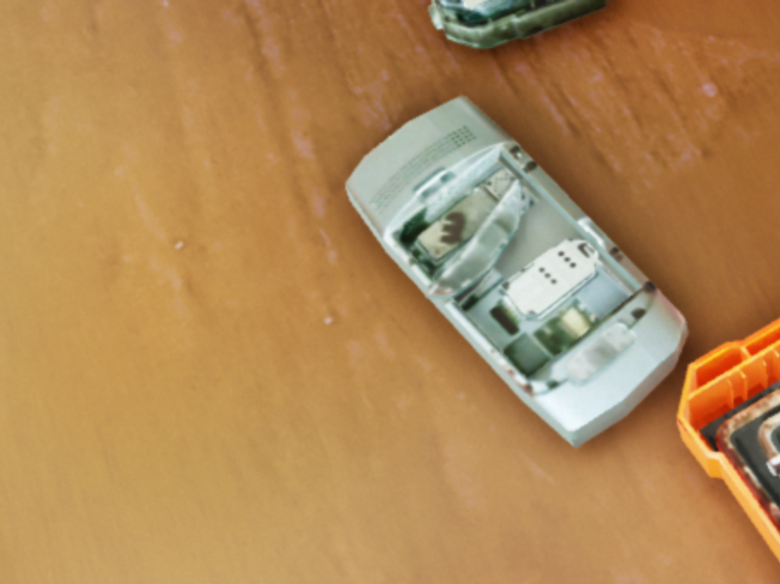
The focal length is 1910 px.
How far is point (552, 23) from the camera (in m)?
0.579
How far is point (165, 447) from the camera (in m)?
0.548
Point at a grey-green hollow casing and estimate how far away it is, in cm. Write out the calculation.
Position in the image: (543, 332)
Opposite edges: (453, 325), (578, 207)
Apparent span = √((578 − 453)² + (325 − 207)²) = 172 px
Physical span ≈ 4.9 cm
Distance = focal length × physical span ÷ apparent span = 1910 × 4.9 ÷ 172 = 54.4 cm
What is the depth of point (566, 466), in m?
0.523
